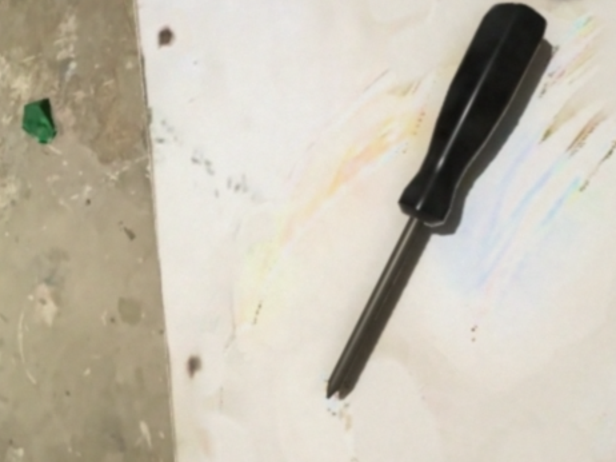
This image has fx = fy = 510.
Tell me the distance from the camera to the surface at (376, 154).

Depth: 235 mm.

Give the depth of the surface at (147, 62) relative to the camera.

I'd estimate 267 mm.

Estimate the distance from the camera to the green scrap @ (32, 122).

Roughly 644 mm.

